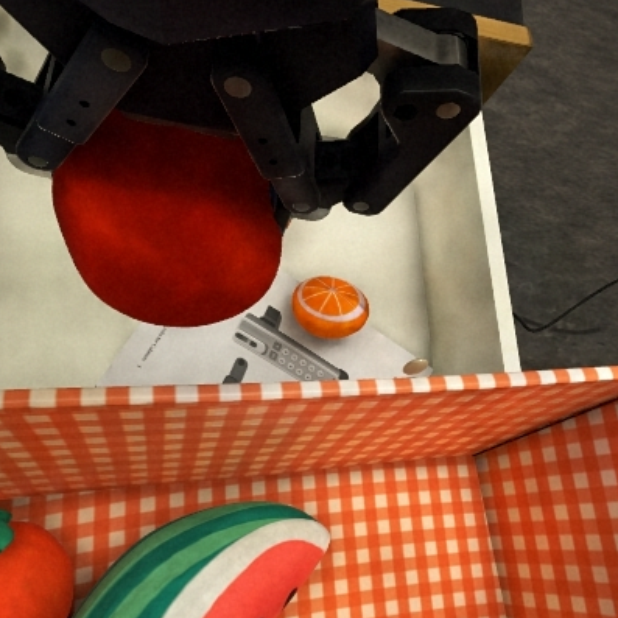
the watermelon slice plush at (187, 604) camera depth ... 5.9 in
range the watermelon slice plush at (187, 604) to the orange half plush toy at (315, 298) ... 10.0 in
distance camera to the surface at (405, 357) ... 16.8 in
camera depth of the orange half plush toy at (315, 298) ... 15.1 in
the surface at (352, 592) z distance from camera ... 8.2 in
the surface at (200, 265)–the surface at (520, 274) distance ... 54.9 in
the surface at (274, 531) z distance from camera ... 7.0 in
